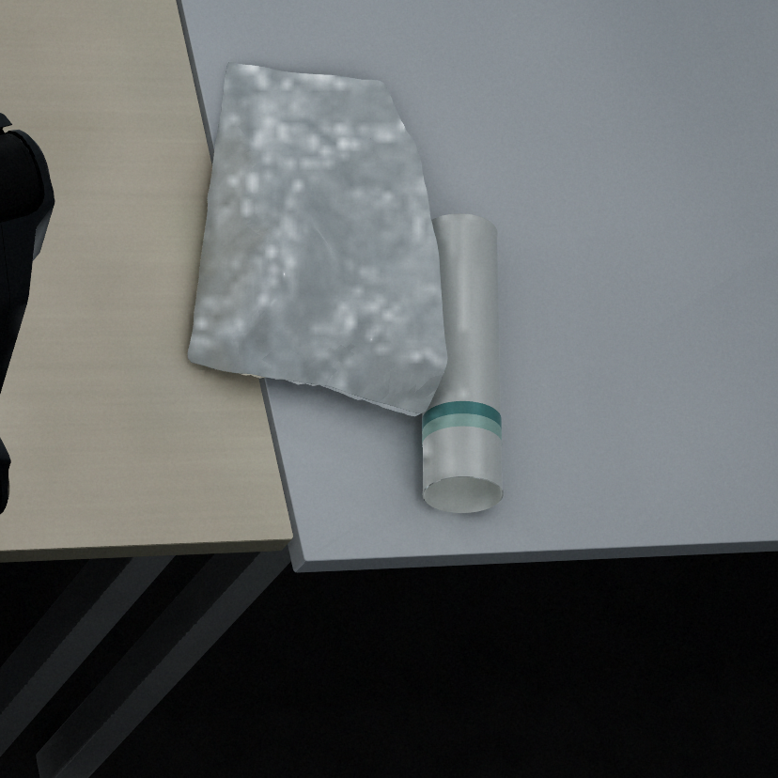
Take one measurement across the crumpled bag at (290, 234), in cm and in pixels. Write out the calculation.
Real size ≈ 20.1 cm
Opposite edges: (205, 224), (438, 253)
Apparent size = √((438 − 205)² + (253 − 224)²) = 235 px
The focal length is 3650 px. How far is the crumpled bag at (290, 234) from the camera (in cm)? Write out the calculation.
Depth = focal length × real size / apparent size = 3650 × 20.1 / 235 = 312.2 cm
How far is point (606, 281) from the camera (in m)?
3.286
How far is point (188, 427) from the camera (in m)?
3.034
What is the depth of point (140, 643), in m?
3.422
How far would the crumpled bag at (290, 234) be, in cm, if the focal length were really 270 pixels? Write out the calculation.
Depth = focal length × real size / apparent size = 270 × 20.1 / 235 = 23.1 cm
